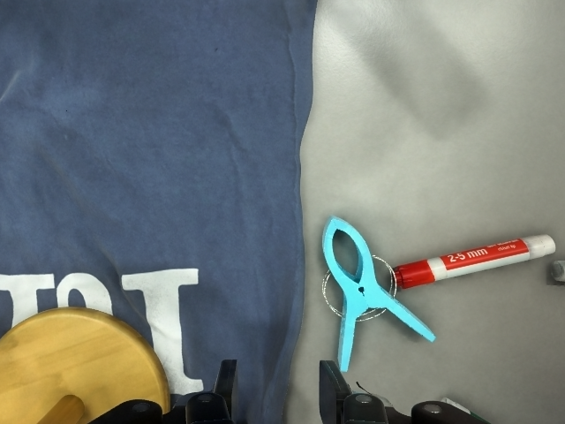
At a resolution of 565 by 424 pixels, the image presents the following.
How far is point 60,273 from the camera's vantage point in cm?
33.0

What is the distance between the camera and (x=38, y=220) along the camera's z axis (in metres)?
0.33

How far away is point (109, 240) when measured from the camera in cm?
32.6

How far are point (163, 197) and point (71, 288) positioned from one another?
0.11 metres

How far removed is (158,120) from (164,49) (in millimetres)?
55

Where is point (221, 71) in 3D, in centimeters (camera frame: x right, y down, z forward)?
(-4.9, -11.1, 31.6)

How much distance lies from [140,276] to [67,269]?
0.208 feet

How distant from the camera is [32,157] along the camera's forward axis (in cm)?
32.2

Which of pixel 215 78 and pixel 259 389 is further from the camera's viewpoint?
pixel 259 389

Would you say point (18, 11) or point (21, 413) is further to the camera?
point (21, 413)

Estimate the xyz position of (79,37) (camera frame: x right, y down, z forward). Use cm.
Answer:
(-16.2, -13.9, 31.1)

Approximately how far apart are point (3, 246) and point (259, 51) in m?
0.27

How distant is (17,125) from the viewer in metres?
0.32

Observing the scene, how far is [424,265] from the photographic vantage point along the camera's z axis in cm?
32.0

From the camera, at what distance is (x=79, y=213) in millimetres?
327

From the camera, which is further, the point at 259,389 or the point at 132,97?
the point at 259,389

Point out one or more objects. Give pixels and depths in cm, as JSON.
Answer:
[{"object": "blue clip", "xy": [356, 298], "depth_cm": 31.4}, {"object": "red marker", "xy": [488, 255], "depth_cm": 31.8}]

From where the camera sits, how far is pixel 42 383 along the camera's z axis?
328 mm
